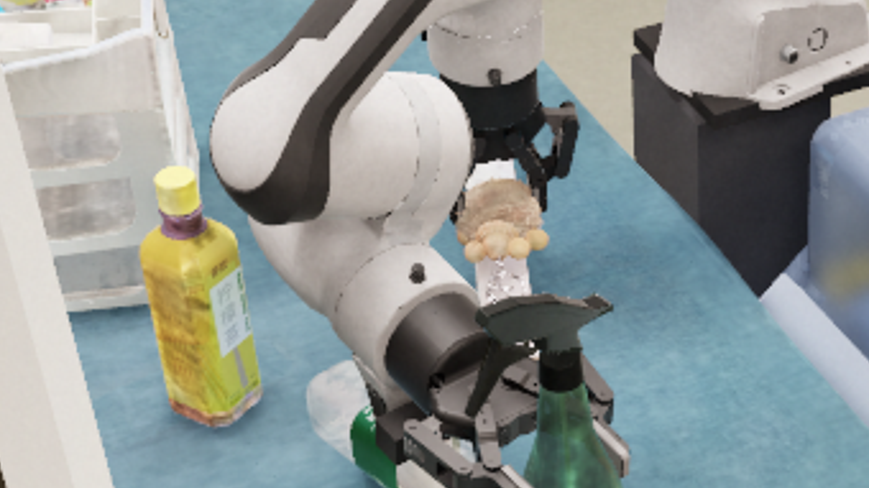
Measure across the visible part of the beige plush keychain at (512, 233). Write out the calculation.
Actual size ≈ 7.0 cm
Edges: (465, 257), (541, 219)
Size in the image = √((541 − 465)² + (257 − 219)²) = 85 px
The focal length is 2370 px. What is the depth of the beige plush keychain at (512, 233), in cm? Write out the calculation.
Distance from the camera = focal length × actual size / size in the image = 2370 × 7.0 / 85 = 195.2 cm
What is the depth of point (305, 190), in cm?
148.7
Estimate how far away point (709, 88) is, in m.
2.163
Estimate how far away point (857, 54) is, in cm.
221.0
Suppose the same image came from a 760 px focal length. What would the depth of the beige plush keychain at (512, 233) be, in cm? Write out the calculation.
Distance from the camera = focal length × actual size / size in the image = 760 × 7.0 / 85 = 62.6 cm
